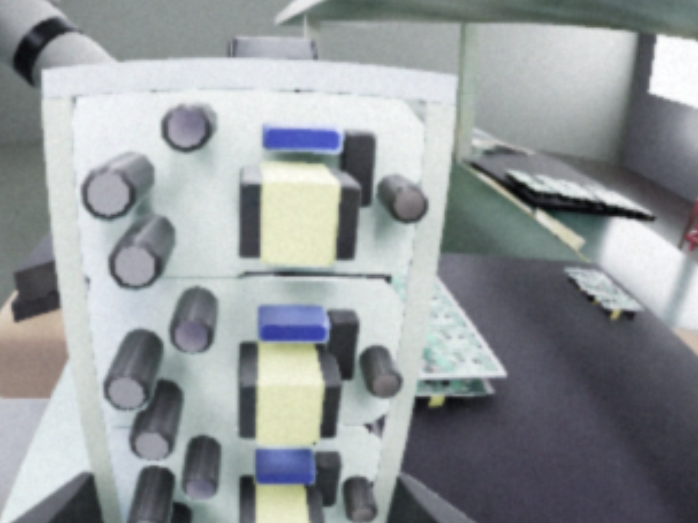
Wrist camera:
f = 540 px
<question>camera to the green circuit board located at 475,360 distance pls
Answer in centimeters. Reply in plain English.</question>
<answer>The green circuit board located at 475,360 lies at roughly 36.1 centimeters from the camera.</answer>
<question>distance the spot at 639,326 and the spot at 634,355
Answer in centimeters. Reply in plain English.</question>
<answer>From the spot at 639,326 to the spot at 634,355 it is 7.3 centimeters.</answer>
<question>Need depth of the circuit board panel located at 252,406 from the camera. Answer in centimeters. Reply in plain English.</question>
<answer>From where the picture was taken, the circuit board panel located at 252,406 is about 7.9 centimeters away.</answer>
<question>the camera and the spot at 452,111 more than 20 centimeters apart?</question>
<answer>No</answer>
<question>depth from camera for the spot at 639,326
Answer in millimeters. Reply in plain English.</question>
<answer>The camera sees the spot at 639,326 at a depth of 518 millimeters.</answer>
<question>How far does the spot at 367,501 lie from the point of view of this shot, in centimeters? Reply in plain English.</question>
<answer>Along the camera's viewing axis, the spot at 367,501 is 9.7 centimeters out.</answer>
